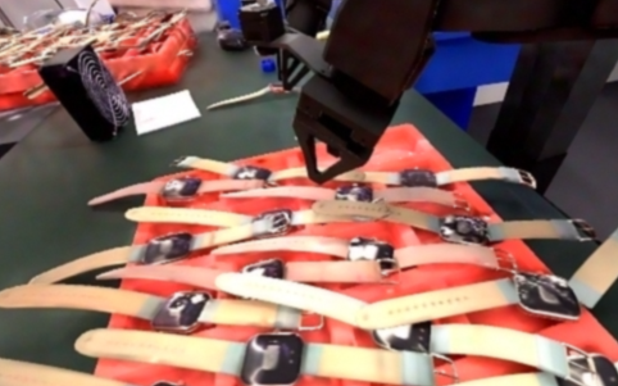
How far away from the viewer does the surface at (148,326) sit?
25.5 cm
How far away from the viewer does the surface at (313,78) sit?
21.7 cm
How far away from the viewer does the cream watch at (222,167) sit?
38.6 cm
